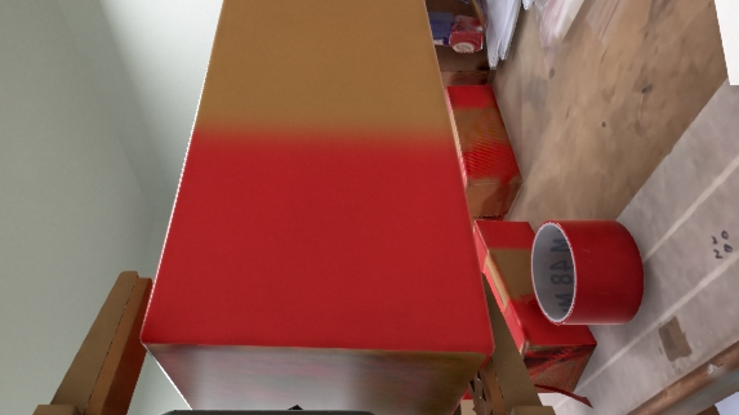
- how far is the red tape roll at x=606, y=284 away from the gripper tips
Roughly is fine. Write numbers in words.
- Thirty-six centimetres
